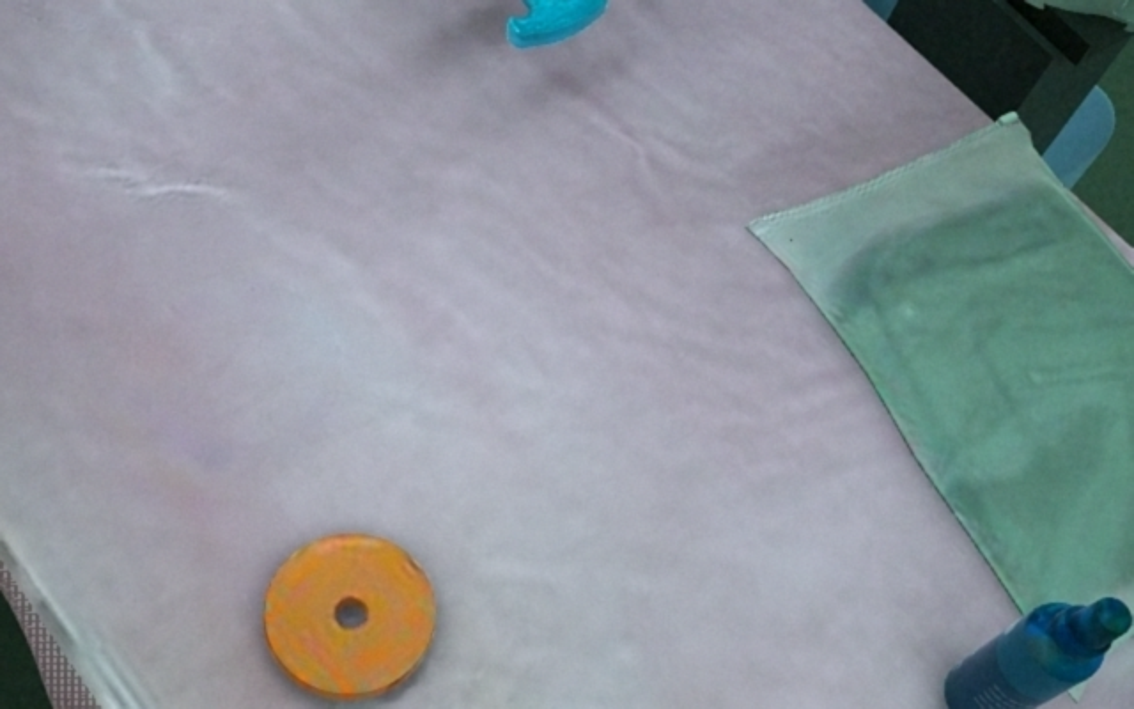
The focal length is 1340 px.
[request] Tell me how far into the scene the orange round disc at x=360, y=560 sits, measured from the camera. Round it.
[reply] 71 cm
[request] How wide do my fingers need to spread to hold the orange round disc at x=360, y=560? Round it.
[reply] 9 cm
